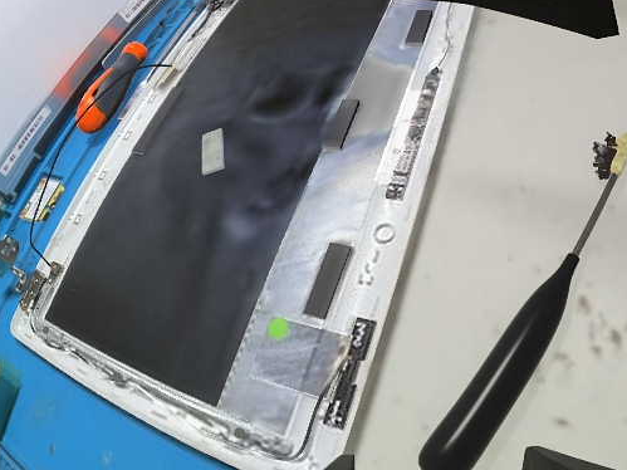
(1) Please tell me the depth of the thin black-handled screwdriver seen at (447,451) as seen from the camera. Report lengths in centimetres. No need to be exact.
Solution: 13 centimetres
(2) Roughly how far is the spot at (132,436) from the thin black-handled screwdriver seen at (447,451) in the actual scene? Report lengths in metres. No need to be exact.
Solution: 0.13 metres
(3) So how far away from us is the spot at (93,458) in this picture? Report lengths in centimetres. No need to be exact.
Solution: 18 centimetres
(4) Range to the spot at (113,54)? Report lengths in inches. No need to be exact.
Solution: 13 inches
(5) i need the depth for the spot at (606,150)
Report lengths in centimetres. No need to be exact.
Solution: 16 centimetres
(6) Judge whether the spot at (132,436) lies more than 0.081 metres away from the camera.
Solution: yes
